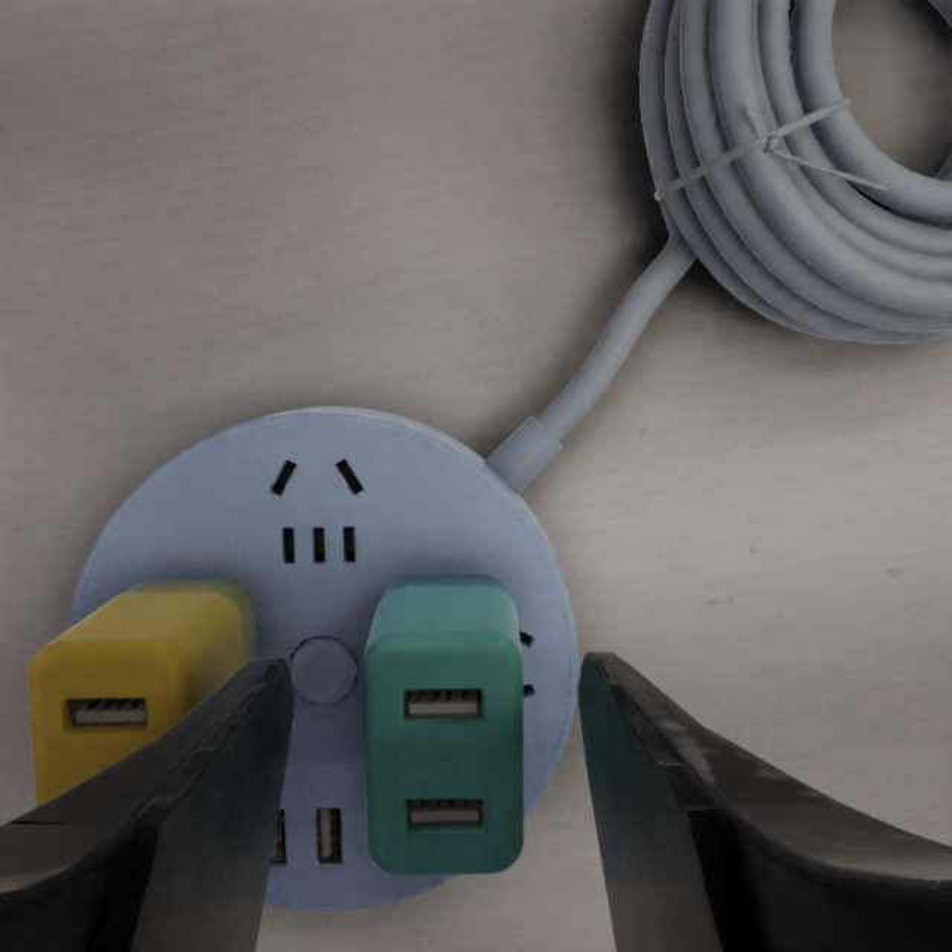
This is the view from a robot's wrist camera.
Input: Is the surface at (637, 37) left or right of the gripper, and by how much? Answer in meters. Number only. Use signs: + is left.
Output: -0.049
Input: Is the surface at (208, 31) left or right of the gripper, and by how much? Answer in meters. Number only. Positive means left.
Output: +0.049
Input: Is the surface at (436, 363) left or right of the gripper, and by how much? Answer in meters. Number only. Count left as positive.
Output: -0.001
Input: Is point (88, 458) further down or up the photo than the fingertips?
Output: Up
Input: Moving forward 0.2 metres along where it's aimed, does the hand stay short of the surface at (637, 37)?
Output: No
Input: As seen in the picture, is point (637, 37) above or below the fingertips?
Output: Above
